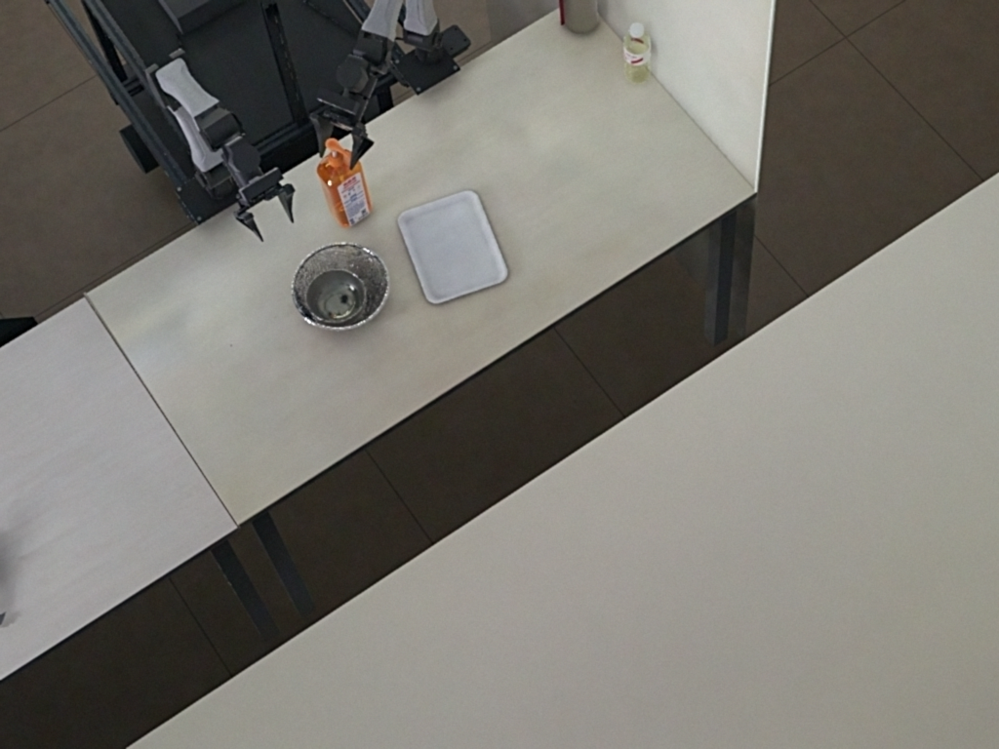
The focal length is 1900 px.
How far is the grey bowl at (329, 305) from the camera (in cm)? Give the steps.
Physical size ~ 13.4 cm
Edges: (305, 298), (365, 298)
Apparent size = 365 - 305 = 60 px
Distance = focal length * physical size / apparent size = 1900 * 13.4 / 60 = 424.3 cm
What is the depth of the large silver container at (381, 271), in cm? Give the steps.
Physical size ~ 21.8 cm
Edges: (291, 287), (389, 287)
Apparent size = 389 - 291 = 98 px
Distance = focal length * physical size / apparent size = 1900 * 21.8 / 98 = 422.7 cm
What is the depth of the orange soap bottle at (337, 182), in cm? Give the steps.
Physical size ~ 10.1 cm
Edges: (321, 188), (363, 175)
Apparent size = sqrt((363 - 321)**2 + (188 - 175)**2) = 44 px
Distance = focal length * physical size / apparent size = 1900 * 10.1 / 44 = 436.1 cm
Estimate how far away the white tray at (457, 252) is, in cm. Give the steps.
Physical size ~ 19.2 cm
Edges: (412, 261), (491, 232)
Apparent size = sqrt((491 - 412)**2 + (261 - 232)**2) = 84 px
Distance = focal length * physical size / apparent size = 1900 * 19.2 / 84 = 434.3 cm
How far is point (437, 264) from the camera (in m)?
4.310
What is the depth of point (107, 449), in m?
4.183
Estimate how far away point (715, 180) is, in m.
4.355
